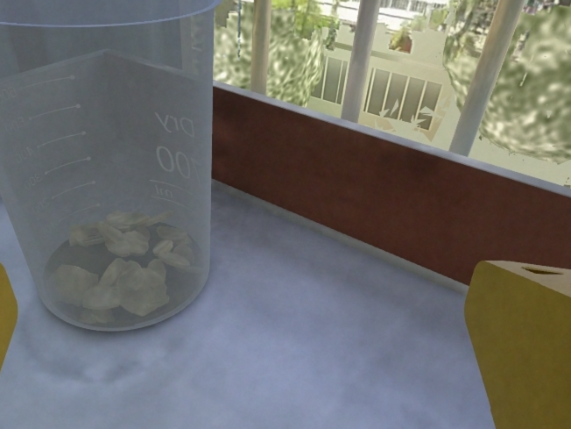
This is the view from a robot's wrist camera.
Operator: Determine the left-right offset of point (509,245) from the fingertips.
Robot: Right by 0.120 m.
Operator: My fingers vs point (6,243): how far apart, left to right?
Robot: Left by 0.134 m.
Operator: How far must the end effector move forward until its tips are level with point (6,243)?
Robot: ~0.136 m.
